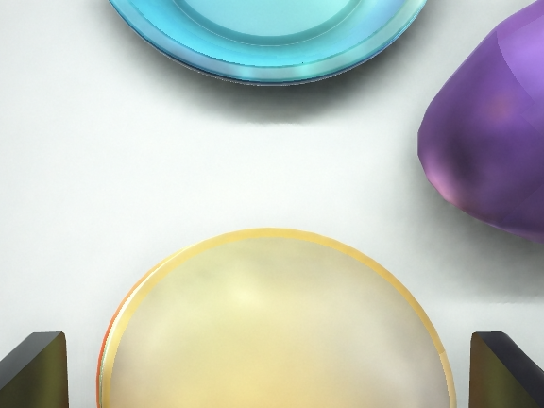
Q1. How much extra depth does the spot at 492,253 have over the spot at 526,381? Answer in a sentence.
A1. The spot at 492,253 is farther by 7.2 cm.

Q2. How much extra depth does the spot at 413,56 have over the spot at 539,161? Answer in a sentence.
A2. The spot at 413,56 is farther by 5.7 cm.

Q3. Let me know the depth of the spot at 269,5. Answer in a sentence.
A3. I'd say 19.4 cm.

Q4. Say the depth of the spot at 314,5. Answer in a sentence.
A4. The camera is 19.4 cm from the spot at 314,5.

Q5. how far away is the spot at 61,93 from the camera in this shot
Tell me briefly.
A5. Looks like 19.4 cm.

